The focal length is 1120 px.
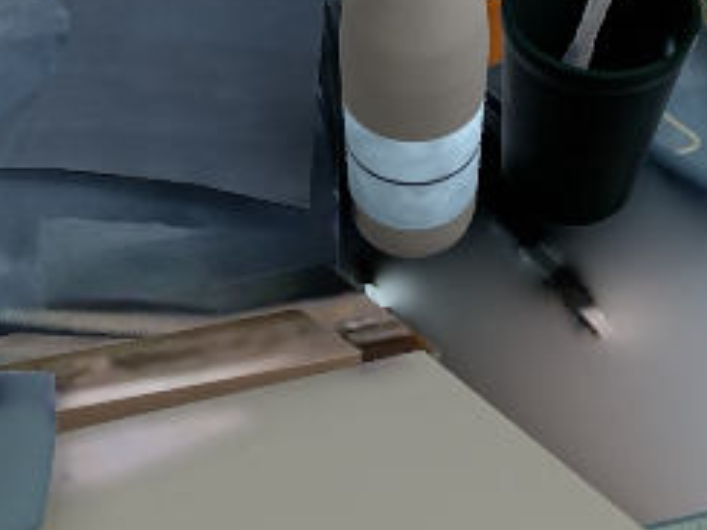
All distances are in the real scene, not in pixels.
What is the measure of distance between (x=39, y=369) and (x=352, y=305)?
0.450ft

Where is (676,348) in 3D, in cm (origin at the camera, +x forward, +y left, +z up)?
(51.9, -14.9, -3.7)

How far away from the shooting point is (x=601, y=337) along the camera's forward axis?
524 millimetres

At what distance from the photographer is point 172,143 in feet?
1.777

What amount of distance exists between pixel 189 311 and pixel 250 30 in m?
0.176

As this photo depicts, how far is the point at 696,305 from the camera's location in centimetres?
53.1

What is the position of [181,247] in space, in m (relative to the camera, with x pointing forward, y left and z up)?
(0.529, 0.080, 0.009)

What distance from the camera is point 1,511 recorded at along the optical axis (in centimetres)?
42.3

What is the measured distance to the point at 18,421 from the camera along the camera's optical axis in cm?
44.2

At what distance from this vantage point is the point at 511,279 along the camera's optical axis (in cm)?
54.2

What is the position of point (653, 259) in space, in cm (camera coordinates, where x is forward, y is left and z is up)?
(54.5, -14.7, 0.4)

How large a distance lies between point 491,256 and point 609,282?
5.8 cm

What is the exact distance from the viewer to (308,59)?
587 mm

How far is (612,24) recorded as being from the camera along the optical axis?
20.80 inches

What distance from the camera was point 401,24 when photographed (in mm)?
421

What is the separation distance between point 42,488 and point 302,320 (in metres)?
0.122
